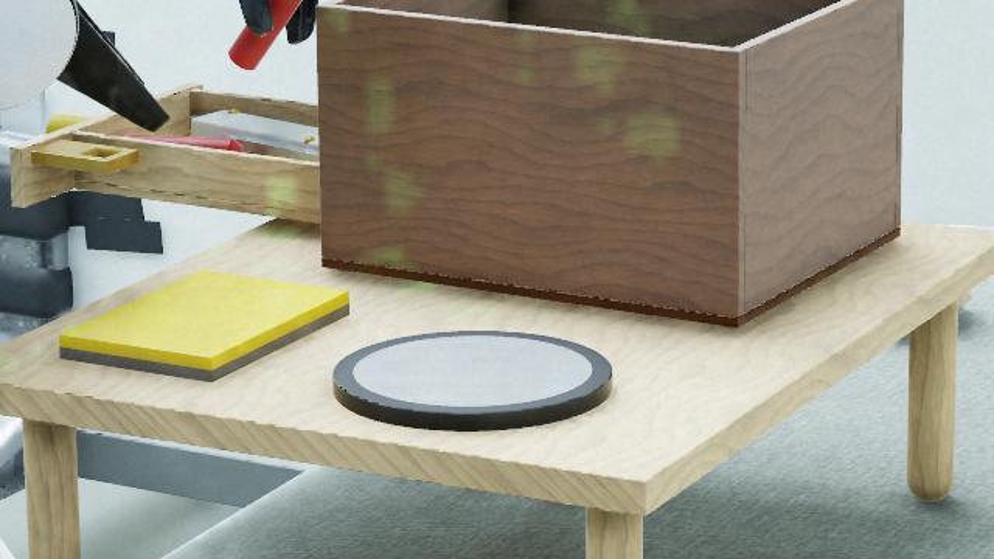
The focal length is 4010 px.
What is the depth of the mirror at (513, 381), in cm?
102.7
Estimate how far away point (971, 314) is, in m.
1.39
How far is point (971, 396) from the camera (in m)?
1.29
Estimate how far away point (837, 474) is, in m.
1.21
